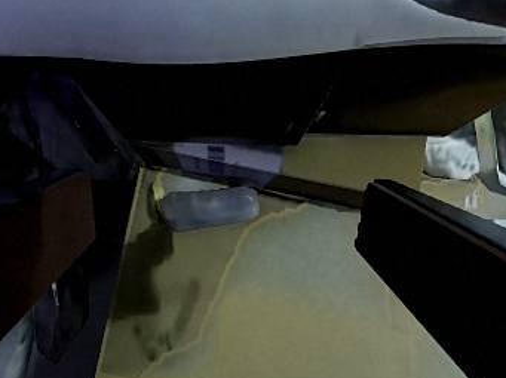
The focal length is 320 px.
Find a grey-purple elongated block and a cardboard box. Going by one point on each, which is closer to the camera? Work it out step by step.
Grey-purple elongated block: pixel (208, 208), depth ≈ 19.8 cm
Cardboard box: pixel (367, 157), depth ≈ 17.7 cm
Comparison: 17.7 < 19.8
Closer: cardboard box
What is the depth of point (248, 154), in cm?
18.1
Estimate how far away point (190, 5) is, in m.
0.087
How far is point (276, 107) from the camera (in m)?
0.135
